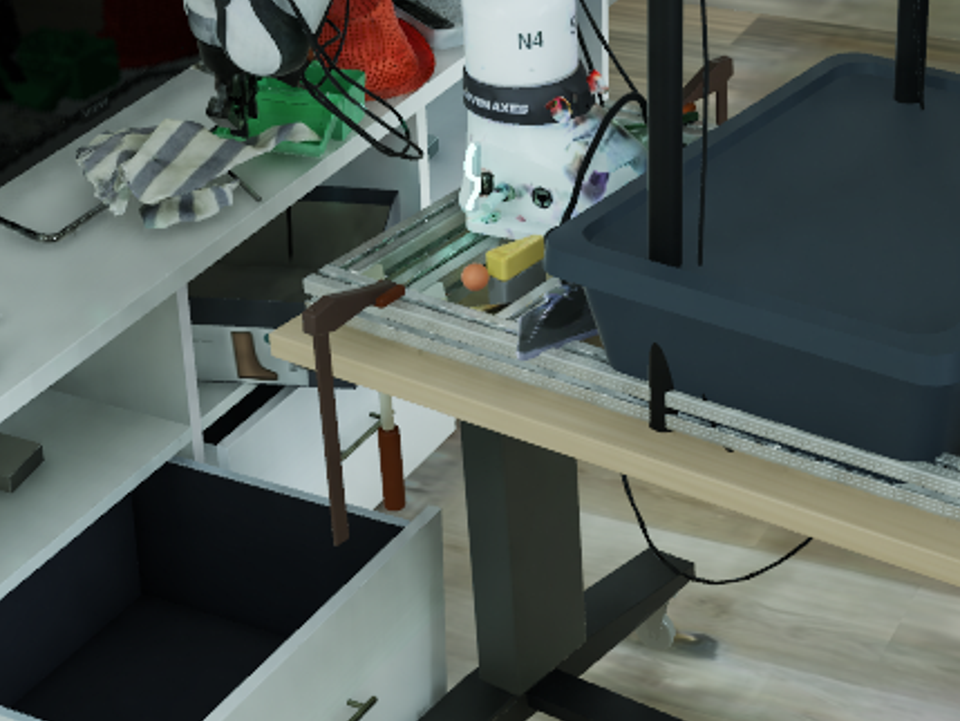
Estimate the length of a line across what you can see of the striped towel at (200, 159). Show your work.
Actual span ≈ 10.9 cm
Endpoints: (193, 121), (211, 214)
Span in pixels = sqrt((211 - 193)^2 + (214 - 121)^2) = 95 px
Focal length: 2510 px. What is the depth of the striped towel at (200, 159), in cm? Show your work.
Distance from the camera = focal length * actual span / span in pixels = 2510 * 10.9 / 95 = 288.0 cm
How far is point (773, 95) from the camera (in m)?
2.401
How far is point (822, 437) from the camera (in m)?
2.080
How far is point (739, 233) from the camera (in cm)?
215.9
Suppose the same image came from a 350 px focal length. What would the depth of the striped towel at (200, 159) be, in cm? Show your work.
Distance from the camera = focal length * actual span / span in pixels = 350 * 10.9 / 95 = 40.2 cm
